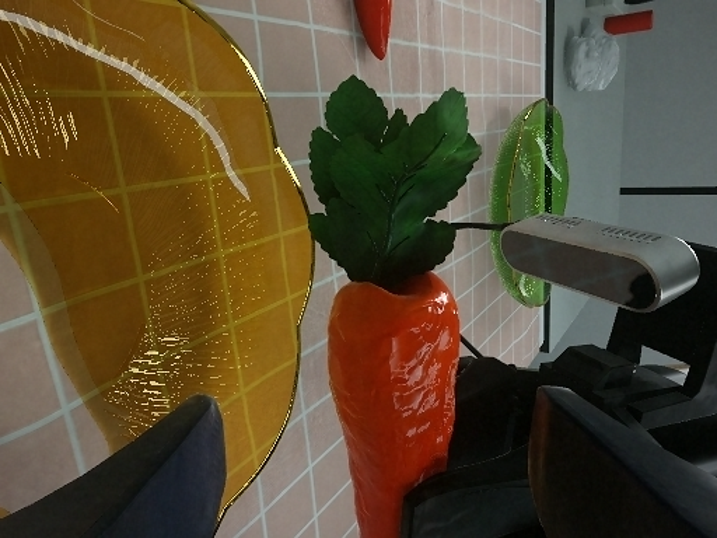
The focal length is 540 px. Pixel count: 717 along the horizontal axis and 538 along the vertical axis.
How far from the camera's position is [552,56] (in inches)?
31.41

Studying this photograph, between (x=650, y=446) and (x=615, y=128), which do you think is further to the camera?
(x=615, y=128)

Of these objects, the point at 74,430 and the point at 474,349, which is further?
the point at 474,349

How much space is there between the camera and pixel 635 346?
24.0 centimetres

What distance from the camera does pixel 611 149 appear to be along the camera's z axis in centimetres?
127.1

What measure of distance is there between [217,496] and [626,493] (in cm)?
7.8

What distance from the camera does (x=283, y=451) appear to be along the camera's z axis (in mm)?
330

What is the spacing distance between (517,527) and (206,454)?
0.12 m

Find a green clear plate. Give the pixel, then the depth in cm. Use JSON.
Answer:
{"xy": [524, 150], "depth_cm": 68.0}

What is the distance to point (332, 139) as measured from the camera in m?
0.16

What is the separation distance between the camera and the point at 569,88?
88.7 centimetres

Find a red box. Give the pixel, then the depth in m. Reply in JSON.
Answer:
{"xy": [632, 24], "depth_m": 1.059}

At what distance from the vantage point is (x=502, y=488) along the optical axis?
0.17 m

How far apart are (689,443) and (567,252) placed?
8.6 centimetres

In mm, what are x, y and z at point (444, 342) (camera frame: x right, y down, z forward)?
(24, 21, 150)

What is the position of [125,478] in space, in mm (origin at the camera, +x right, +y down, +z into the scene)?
(-35, 31, 80)

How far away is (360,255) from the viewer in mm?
156

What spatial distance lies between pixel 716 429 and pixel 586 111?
918 millimetres

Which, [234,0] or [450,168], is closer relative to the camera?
[450,168]
